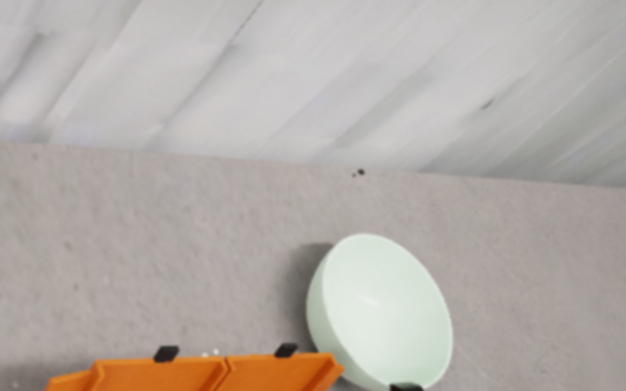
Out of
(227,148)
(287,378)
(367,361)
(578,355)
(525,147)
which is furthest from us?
(525,147)

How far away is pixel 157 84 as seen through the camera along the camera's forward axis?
574 mm

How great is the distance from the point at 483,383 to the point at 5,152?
45.5cm

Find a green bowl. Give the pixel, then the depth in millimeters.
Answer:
[367, 313], 683 millimeters

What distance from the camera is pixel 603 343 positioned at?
0.879m

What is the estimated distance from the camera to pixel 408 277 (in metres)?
0.684

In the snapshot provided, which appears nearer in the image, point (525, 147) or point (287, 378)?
point (287, 378)

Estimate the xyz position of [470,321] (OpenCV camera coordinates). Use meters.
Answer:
(0.142, 0.117, 0.766)

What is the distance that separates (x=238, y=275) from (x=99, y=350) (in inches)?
5.50

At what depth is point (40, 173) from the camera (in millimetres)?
556

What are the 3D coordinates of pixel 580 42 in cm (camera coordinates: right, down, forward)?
(22.2, -12.9, 73.0)

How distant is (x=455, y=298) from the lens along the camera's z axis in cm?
76.9

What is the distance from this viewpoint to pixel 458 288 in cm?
77.9

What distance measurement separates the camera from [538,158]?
3.125 ft

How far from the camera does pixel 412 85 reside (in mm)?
712

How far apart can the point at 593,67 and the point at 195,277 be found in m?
0.411

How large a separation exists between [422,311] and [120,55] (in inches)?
12.76

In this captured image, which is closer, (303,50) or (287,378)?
(287,378)
